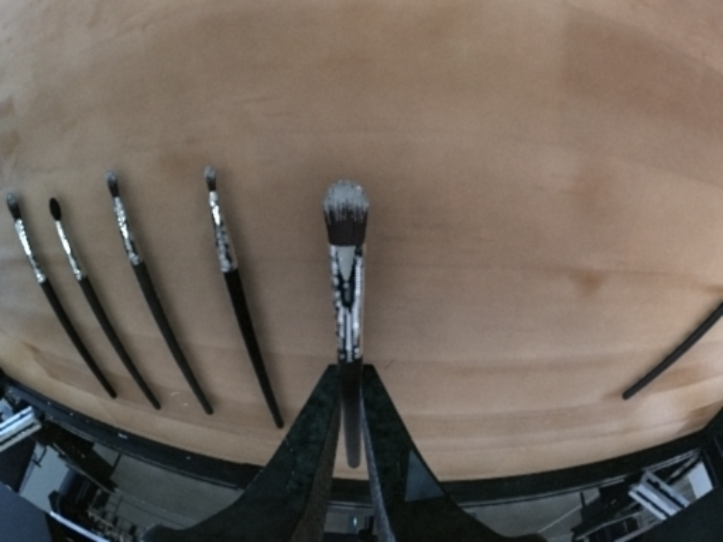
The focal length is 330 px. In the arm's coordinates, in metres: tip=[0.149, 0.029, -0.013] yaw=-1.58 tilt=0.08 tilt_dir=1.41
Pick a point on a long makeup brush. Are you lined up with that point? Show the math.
Long makeup brush: at (43, 280)
Where the gripper would land: (356, 333)
Error right in the picture ≈ -0.176 m
Error up in the picture ≈ 0.017 m
Picture right, in the arm's axes = (cos(yaw), sin(yaw)) = (cos(-1.58), sin(-1.58)) = (-0.009, -1.000)
Picture up, in the arm's axes = (-sin(yaw), cos(yaw)) = (1.000, -0.009)
Move = error right × picture right + error up × picture up = -0.176 × (-0.009, -1.000) + 0.017 × (1.000, -0.009) = (0.019, 0.176) m
Target = tip + move = (0.149, 0.029) + (0.019, 0.176) = (0.168, 0.205) m
Distance to move = √(0.019² + 0.176²) = 0.177 m
Lined up (within 0.02 m)? 0.177 ≥ 0.02, so no
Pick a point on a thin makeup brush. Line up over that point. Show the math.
Thin makeup brush: at (86, 282)
Where the gripper would land: (356, 333)
Error right in the picture ≈ -0.132 m
Error up in the picture ≈ 0.018 m
Picture right, in the arm's axes = (cos(yaw), sin(yaw)) = (cos(-1.58), sin(-1.58)) = (-0.009, -1.000)
Picture up, in the arm's axes = (-sin(yaw), cos(yaw)) = (1.000, -0.009)
Move = error right × picture right + error up × picture up = -0.132 × (-0.009, -1.000) + 0.018 × (1.000, -0.009) = (0.019, 0.132) m
Target = tip + move = (0.149, 0.029) + (0.019, 0.132) = (0.168, 0.161) m
Distance to move = √(0.019² + 0.132²) = 0.133 m
Lined up already (within 0.02 m)? 0.133 ≥ 0.02, so no
